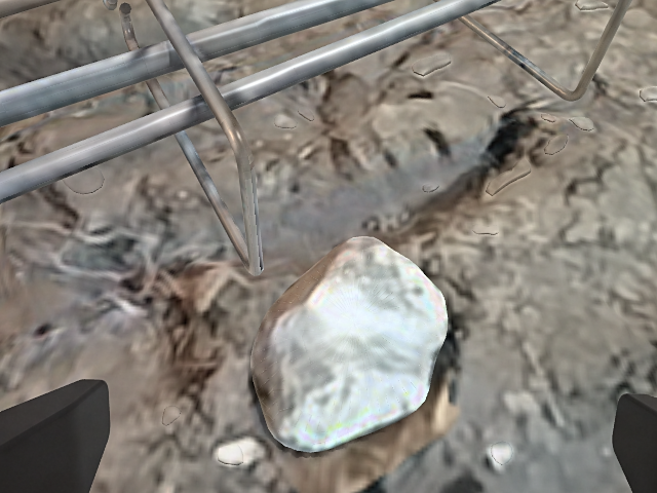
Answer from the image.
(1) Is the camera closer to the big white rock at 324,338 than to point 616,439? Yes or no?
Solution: no
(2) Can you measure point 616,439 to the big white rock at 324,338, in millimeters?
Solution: Roughly 263 millimeters.
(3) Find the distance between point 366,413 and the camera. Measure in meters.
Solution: Its depth is about 0.354 meters.
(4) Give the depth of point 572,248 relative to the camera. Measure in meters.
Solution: That's 0.431 meters.
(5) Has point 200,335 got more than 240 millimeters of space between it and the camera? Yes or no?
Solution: yes
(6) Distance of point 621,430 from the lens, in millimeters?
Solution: Somewhere near 105 millimeters.
